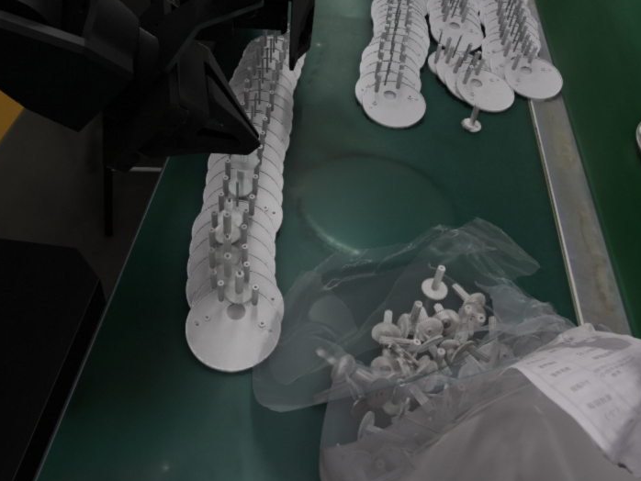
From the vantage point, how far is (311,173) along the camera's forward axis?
584 mm

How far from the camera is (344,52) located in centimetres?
72.8

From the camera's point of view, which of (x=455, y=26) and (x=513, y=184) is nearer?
(x=513, y=184)

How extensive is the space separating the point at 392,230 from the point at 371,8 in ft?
1.193

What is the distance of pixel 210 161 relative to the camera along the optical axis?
1.865 feet

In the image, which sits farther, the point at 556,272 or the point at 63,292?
the point at 63,292

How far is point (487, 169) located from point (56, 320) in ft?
2.472

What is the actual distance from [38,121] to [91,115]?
1529 millimetres

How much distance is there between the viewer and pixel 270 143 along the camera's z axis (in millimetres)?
592

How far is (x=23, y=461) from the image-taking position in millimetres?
897

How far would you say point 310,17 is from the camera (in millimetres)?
600

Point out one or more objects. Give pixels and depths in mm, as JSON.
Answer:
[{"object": "metal rail", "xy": [583, 269], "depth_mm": 531}, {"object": "disc", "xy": [541, 81], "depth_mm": 709}]

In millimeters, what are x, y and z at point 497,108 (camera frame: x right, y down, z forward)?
(187, -140, 677)

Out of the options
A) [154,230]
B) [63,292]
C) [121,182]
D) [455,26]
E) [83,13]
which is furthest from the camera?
[121,182]

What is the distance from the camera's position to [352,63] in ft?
2.344

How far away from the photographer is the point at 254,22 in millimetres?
631

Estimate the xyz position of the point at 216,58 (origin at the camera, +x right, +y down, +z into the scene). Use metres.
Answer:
(-0.112, -0.196, 0.695)

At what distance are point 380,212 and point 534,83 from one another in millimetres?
282
